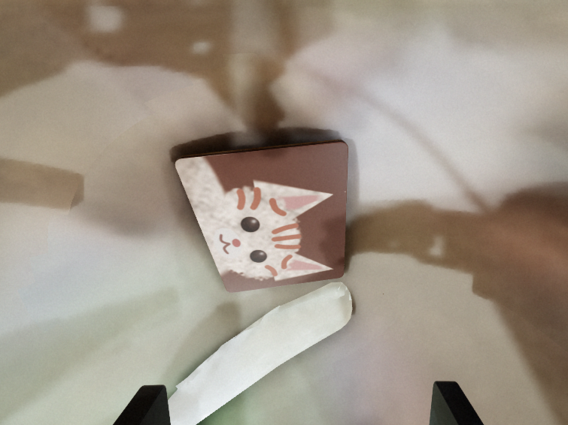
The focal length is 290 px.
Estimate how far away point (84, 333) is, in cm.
15.0
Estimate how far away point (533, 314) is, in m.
0.14
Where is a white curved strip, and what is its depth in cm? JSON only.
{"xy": [228, 376], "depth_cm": 18.1}
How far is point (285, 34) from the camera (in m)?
0.08
